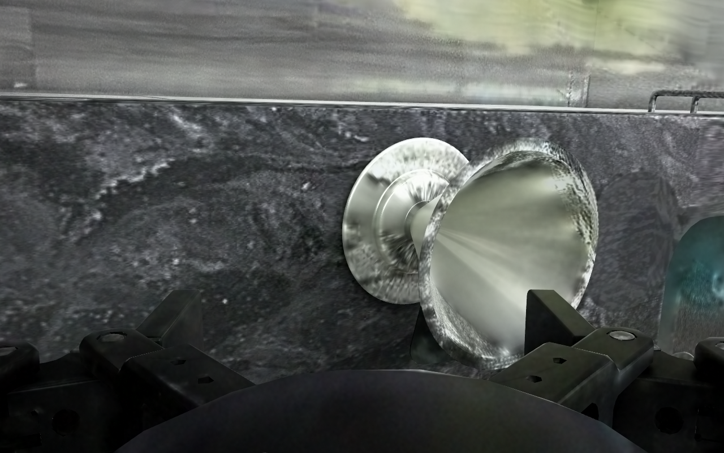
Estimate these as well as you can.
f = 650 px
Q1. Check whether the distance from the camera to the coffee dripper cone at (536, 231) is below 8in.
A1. No

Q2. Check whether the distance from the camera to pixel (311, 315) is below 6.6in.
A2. No

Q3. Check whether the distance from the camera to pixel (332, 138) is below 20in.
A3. Yes

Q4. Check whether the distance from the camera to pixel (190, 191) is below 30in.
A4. Yes

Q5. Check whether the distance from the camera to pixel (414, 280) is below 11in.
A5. No

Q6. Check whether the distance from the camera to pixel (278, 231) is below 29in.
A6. Yes

